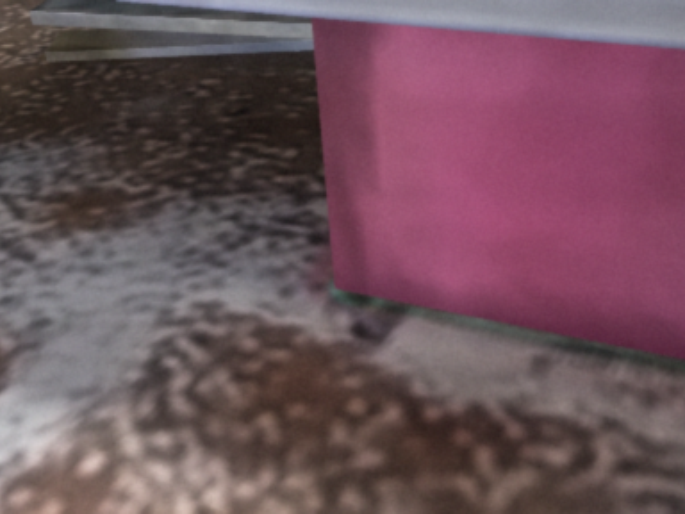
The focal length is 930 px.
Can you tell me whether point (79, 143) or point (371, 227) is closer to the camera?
point (371, 227)

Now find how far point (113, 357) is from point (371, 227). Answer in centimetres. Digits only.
4.7

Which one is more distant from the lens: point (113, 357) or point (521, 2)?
point (113, 357)

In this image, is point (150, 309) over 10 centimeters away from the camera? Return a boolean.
True

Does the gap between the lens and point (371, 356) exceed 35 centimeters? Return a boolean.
False

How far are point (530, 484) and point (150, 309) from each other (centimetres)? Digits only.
7.1

